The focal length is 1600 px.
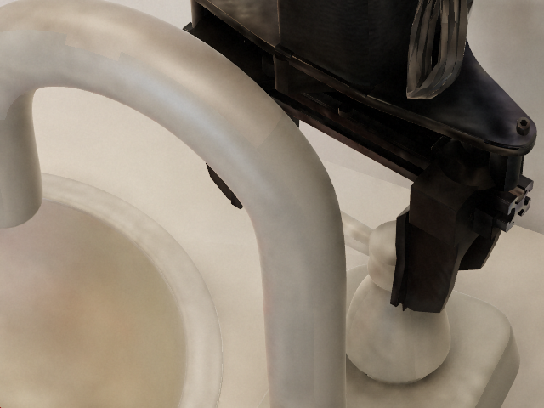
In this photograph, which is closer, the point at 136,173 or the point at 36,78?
the point at 36,78

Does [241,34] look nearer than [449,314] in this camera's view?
Yes

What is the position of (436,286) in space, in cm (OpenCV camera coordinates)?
(4.0, 2.0, 39.4)

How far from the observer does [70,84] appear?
0.33 meters

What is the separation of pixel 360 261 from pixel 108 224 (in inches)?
3.19

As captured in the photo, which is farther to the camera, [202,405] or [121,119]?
[121,119]

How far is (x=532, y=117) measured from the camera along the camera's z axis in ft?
1.53

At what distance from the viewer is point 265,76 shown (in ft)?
1.26

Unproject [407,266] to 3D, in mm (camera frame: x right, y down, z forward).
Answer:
(33, 15, 396)

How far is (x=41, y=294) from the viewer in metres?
0.53

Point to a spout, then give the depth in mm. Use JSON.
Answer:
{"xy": [299, 319], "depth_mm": 354}

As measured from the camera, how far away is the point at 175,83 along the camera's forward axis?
1.052 ft

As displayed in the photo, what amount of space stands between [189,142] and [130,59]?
2.1 cm

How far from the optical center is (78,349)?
0.53 meters

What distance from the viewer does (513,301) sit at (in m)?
0.48

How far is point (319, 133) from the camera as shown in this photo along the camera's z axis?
516 mm

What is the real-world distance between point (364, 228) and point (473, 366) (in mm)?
56

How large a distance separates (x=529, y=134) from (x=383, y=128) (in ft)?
0.13
